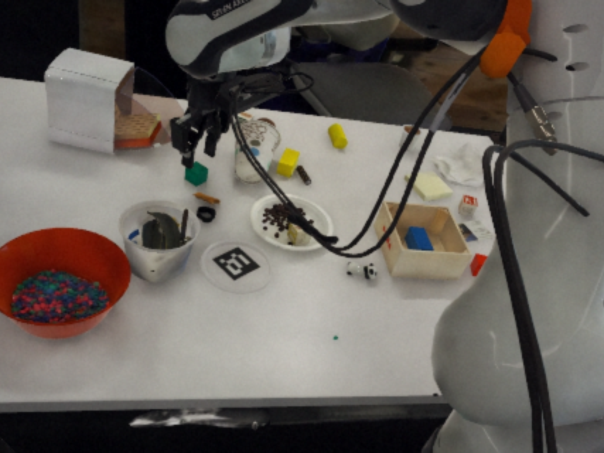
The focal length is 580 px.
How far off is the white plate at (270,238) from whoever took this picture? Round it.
roughly 98 centimetres
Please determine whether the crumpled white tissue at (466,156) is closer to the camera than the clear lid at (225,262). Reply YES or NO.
NO
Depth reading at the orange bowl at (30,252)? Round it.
roughly 81 centimetres
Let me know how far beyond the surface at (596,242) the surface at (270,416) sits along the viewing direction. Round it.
roughly 36 centimetres
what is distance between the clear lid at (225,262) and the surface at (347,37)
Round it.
roughly 157 centimetres
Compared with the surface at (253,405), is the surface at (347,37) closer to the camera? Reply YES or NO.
NO
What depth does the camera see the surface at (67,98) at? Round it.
roughly 102 centimetres
